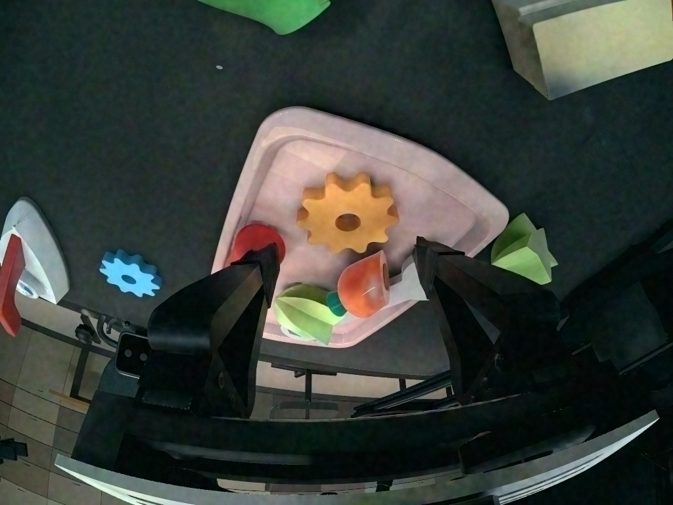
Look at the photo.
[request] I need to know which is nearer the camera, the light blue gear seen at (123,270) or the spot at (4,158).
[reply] spot at (4,158)
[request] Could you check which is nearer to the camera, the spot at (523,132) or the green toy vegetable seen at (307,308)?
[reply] spot at (523,132)
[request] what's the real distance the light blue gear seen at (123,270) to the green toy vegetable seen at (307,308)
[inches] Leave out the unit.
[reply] 5.7
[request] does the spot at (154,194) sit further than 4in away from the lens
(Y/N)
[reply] Y.
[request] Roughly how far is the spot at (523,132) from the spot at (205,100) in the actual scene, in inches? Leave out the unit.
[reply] 6.0
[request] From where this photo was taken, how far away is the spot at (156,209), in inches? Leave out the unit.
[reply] 6.6
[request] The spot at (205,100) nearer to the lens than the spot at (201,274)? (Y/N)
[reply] Y.
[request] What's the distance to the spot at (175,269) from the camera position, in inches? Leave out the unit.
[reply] 8.5
